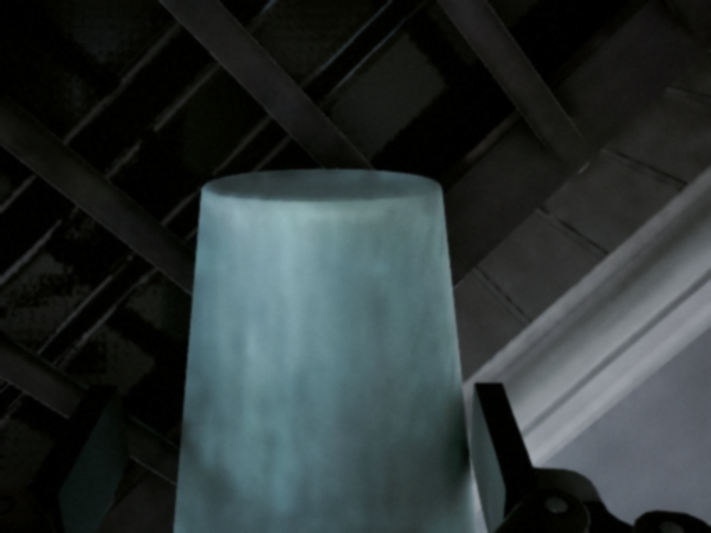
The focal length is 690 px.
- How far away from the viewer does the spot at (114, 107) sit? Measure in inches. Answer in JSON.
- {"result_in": 8.7}
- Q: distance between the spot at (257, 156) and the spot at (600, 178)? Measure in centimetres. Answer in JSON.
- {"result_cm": 19.3}
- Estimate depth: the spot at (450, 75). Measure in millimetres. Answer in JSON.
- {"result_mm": 217}
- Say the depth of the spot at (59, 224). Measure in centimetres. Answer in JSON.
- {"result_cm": 21.7}
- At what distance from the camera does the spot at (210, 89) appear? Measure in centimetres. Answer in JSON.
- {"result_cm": 21.1}
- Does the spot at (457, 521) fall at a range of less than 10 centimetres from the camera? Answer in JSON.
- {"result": false}
